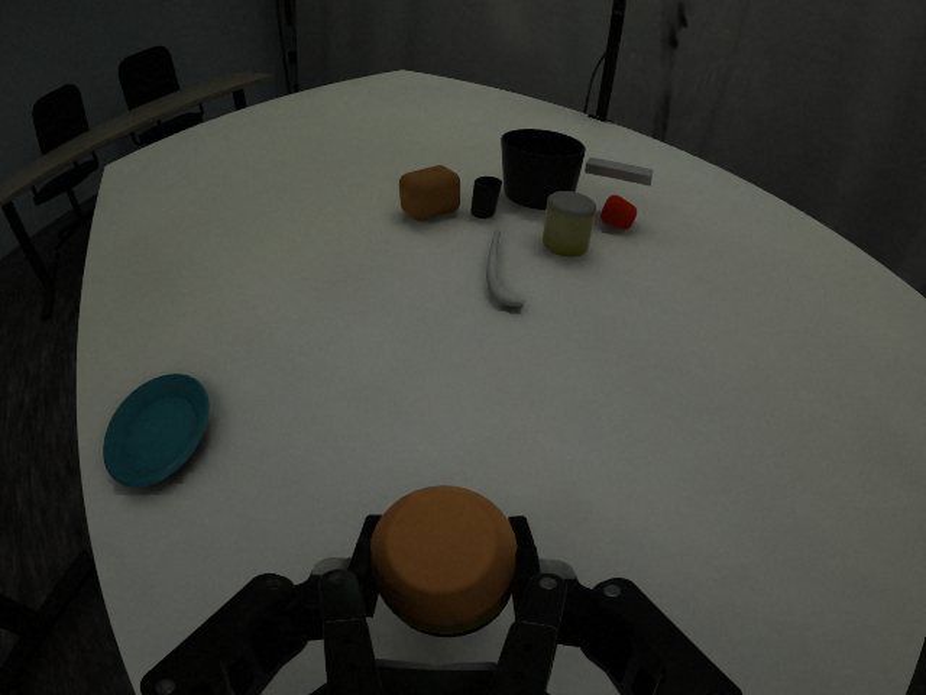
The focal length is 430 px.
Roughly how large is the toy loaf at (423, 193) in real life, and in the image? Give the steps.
Actual size ≈ 6.4 cm
Edge pixels: (400, 200), (459, 185)
Size in pixels = √((459 − 400)² + (200 − 185)²) = 61 px
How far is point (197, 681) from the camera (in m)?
0.064
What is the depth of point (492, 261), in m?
0.374
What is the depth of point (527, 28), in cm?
138.3
